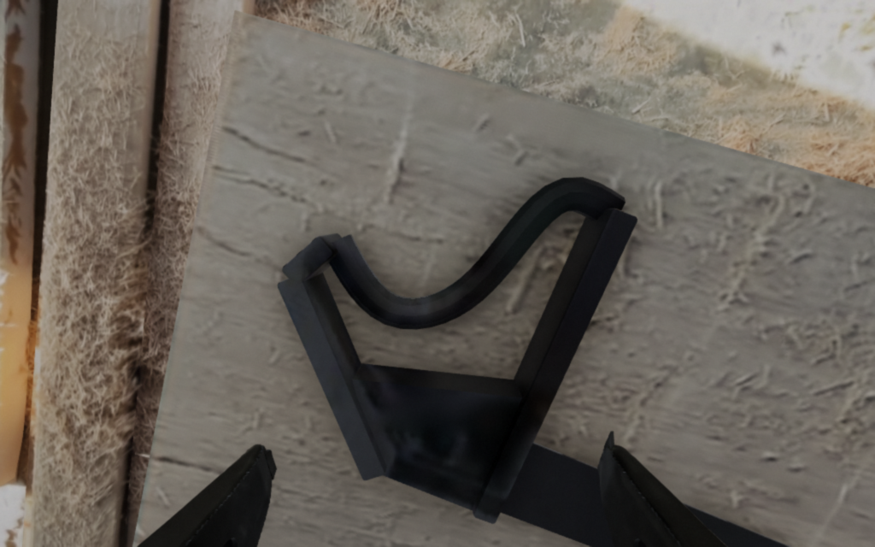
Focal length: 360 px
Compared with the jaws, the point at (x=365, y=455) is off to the left.
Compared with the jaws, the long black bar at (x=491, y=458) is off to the right.
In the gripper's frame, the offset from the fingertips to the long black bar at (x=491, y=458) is 0.017 meters right, 0.014 meters down and 0.010 meters forward.
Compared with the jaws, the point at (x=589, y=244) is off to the right.
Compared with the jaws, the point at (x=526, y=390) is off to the right.
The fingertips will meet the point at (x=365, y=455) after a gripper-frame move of 0.022 meters left, 0.011 meters down and 0.008 meters forward.
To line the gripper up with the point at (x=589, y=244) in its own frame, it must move 0.049 meters up.
